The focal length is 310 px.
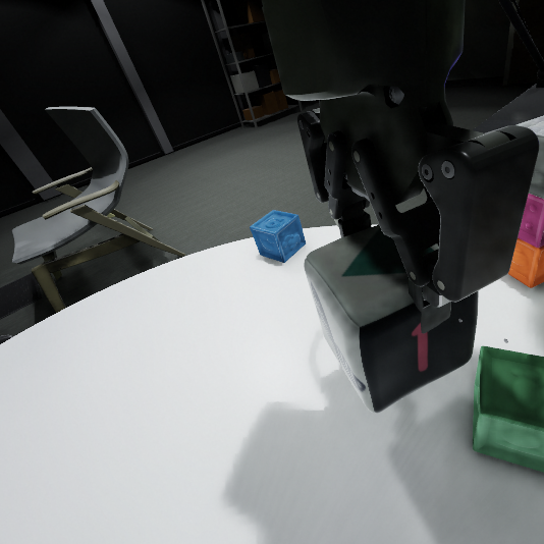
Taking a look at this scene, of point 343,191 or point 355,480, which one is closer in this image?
point 343,191

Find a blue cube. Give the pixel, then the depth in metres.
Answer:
(273, 230), 0.445 metres

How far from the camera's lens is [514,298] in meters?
0.284

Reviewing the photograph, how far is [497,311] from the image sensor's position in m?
0.282

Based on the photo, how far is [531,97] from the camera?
676 mm

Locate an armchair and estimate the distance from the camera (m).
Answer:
(78, 211), 1.788 m

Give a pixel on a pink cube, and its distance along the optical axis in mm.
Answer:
[542, 216], 238 mm

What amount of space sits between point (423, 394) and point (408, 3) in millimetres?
269

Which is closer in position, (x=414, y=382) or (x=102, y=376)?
(x=414, y=382)

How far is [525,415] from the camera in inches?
6.77

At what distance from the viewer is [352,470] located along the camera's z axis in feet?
0.768

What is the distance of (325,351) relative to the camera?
320mm

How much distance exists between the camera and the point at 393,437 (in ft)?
0.782

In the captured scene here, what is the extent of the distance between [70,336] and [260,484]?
351mm

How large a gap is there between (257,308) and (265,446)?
167mm

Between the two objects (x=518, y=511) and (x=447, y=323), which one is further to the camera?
(x=518, y=511)

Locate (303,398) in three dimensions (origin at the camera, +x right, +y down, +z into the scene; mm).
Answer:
(39, 112, 291)

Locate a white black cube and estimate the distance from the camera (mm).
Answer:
(336, 274), 171 mm

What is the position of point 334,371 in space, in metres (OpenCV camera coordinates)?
(0.071, 0.093, 0.300)

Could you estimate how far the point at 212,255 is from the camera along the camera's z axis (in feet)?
1.788

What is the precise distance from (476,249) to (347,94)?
69 mm
